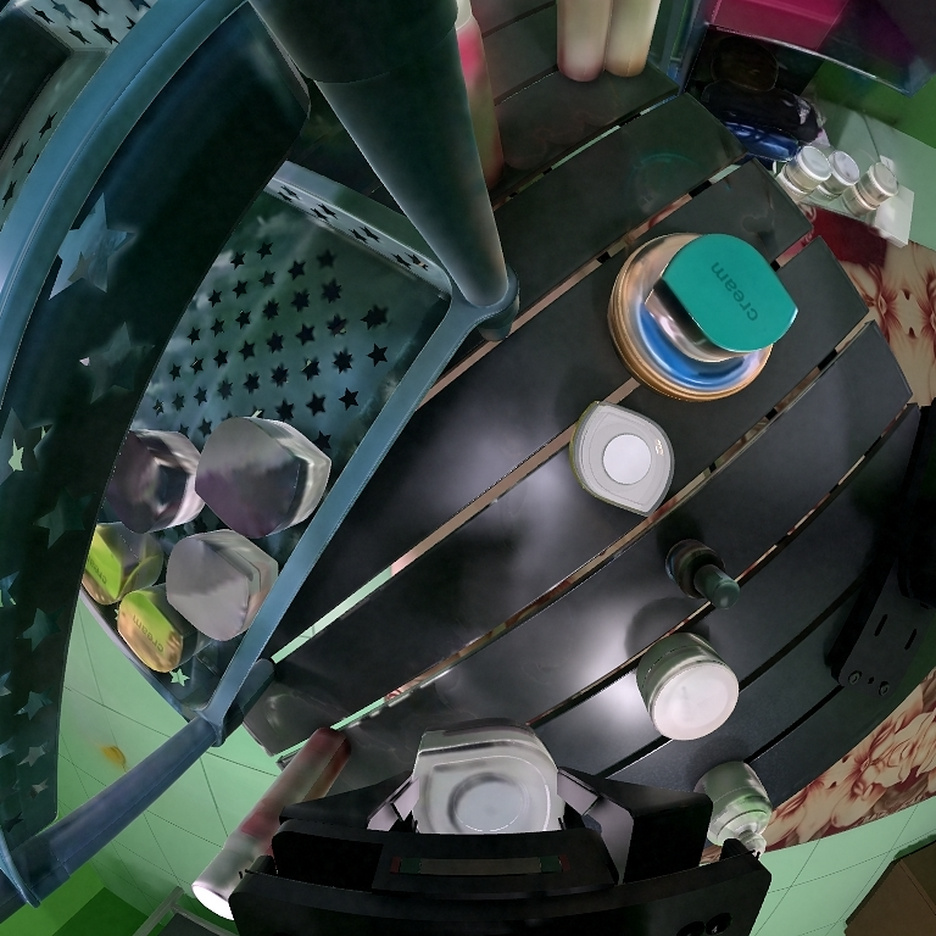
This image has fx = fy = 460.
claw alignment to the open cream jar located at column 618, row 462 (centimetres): 6.0 to the right / 12.9 up
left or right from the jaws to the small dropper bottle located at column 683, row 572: right
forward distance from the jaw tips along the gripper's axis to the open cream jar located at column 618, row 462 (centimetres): 3.7
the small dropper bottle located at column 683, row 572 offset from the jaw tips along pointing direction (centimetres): 5.0
